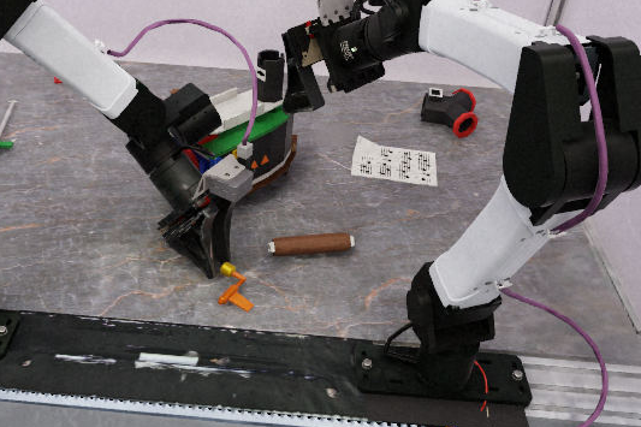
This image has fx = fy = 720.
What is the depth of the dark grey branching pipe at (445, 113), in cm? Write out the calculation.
Real span ≈ 9.2 cm
Edge pixels: (421, 113), (473, 113)
Span in the image = 473 − 421 = 52 px
Depth = focal length × real span / span in the image = 720 × 9.2 / 52 = 127.4 cm
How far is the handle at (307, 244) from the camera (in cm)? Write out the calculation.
Real span ≈ 12.1 cm
Edge pixels: (268, 247), (353, 241)
Span in the image = √((353 − 268)² + (247 − 241)²) = 85 px
Depth = focal length × real span / span in the image = 720 × 12.1 / 85 = 102.5 cm
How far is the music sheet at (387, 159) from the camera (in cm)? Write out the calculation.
Real span ≈ 14.0 cm
Edge pixels: (353, 155), (436, 167)
Span in the image = √((436 − 353)² + (167 − 155)²) = 84 px
Depth = focal length × real span / span in the image = 720 × 14.0 / 84 = 120.0 cm
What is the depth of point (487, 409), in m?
0.81
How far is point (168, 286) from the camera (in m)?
0.95
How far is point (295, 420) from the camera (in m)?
0.79
